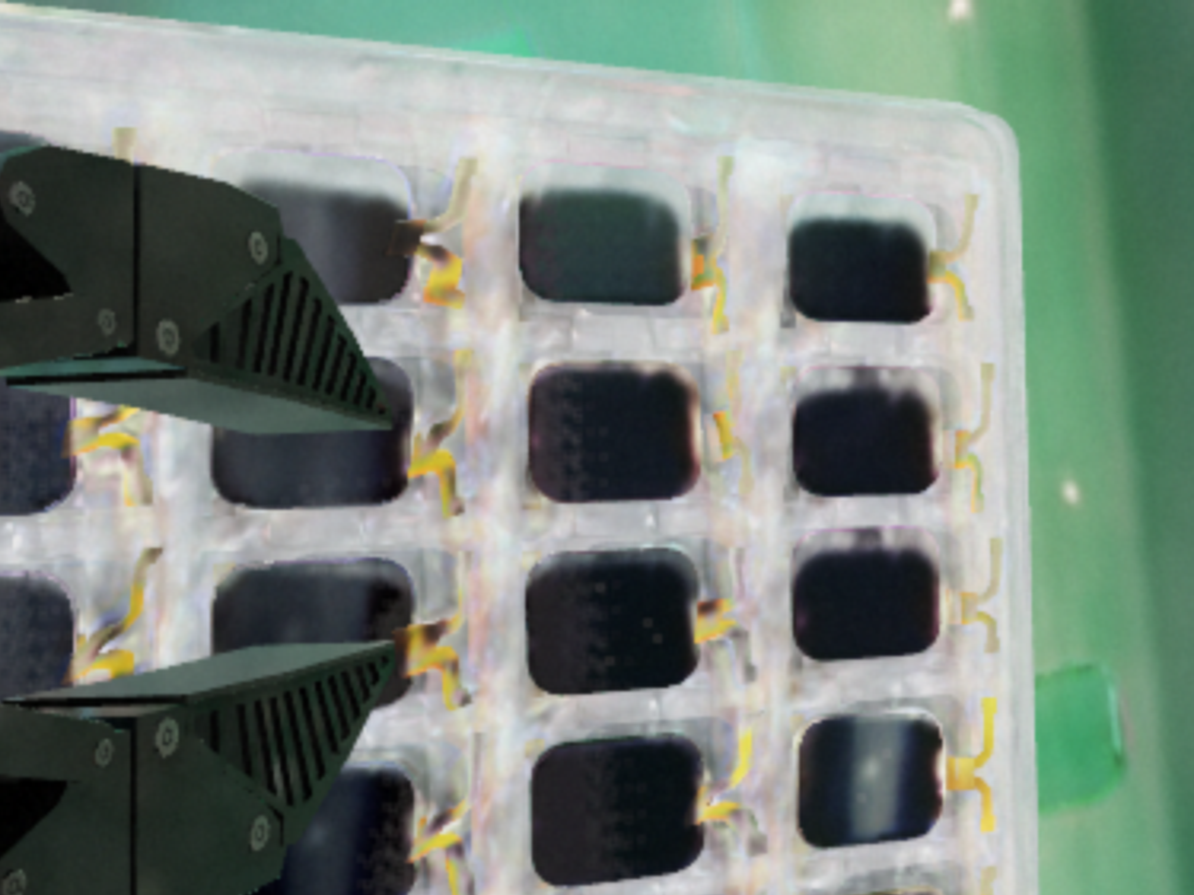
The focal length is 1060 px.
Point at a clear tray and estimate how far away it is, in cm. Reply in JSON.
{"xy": [310, 103], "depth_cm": 25.2}
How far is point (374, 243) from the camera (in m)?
0.257
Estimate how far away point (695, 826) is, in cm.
27.8
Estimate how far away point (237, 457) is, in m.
0.247
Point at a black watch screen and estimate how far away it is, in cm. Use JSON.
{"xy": [845, 801], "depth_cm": 29.1}
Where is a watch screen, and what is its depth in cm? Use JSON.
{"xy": [577, 651], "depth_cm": 27.0}
